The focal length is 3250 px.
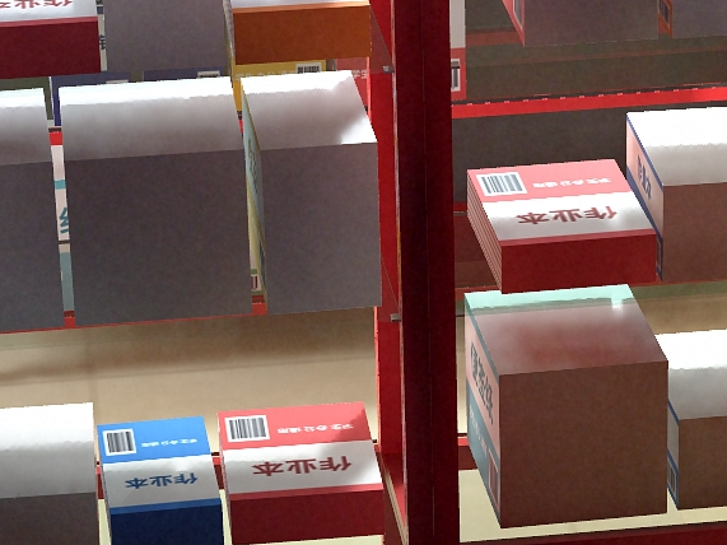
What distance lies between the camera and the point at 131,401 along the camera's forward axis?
4.55 metres

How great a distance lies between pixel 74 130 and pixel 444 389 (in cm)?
51.2

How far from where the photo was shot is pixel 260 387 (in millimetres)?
4579

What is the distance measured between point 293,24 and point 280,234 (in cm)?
24.5

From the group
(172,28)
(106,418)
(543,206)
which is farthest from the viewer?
(106,418)

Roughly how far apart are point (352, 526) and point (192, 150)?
1.674 ft

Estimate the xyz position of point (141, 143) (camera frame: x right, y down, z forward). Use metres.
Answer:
(-0.247, -0.144, 3.623)

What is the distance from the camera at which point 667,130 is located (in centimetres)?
383.4

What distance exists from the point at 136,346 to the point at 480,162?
60.6 cm

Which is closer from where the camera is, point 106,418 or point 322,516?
point 322,516

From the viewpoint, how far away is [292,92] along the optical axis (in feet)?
12.34

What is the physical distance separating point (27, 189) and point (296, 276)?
1.043 ft

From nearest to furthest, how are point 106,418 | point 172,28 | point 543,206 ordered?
point 172,28, point 543,206, point 106,418

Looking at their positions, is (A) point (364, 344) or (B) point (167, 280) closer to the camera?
(B) point (167, 280)

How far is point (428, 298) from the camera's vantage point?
3.66 metres

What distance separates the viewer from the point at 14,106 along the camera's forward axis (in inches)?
147.40

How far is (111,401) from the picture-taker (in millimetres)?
4552

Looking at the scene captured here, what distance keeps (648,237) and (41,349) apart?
1.30 metres

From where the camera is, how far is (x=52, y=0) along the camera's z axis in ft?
11.79

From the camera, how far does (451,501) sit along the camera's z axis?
3758 mm

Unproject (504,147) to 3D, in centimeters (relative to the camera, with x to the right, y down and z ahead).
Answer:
(21.3, -18.9, 490.5)

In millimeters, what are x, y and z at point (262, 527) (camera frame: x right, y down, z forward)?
(-117, 298, 3793)

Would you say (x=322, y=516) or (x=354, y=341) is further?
(x=354, y=341)
